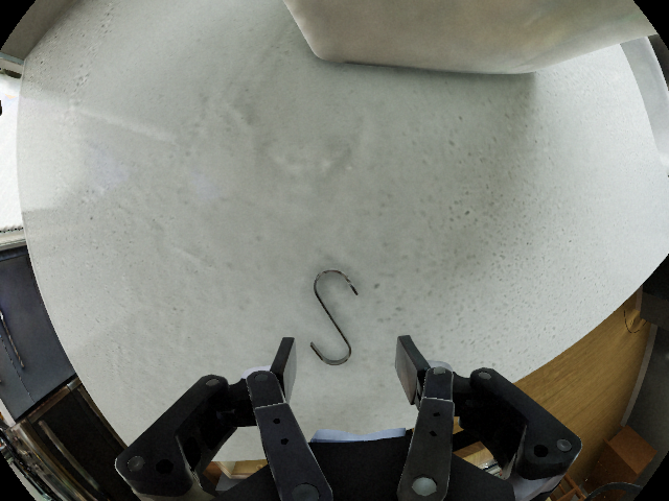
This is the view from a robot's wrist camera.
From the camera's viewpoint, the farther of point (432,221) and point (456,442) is point (456,442).
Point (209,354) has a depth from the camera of 0.189 m.
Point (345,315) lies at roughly 0.183 m from the camera.
